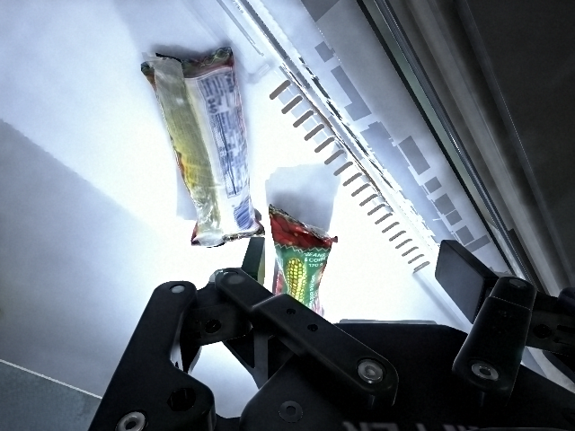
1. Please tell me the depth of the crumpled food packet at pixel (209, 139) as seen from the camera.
About 24.3 cm.
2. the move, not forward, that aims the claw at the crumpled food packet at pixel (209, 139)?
Left by 9.1 cm, then up by 4.5 cm.
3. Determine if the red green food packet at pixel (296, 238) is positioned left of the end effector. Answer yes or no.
Yes.
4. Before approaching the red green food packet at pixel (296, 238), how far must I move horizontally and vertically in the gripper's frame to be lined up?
Left by 2.4 cm, then down by 4.9 cm.
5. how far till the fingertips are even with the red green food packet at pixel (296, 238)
About 12.0 cm.
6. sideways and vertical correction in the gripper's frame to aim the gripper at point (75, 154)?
Left by 21.2 cm, then up by 2.9 cm.
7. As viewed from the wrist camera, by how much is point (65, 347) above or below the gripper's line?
Down by 21.4 cm.
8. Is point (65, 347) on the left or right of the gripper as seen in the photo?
Left.
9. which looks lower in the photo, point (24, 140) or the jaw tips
The jaw tips.
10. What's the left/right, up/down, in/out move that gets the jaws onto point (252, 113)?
Left by 6.2 cm, then up by 6.2 cm, then forward by 13.1 cm.
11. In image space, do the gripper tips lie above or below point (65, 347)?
Above.
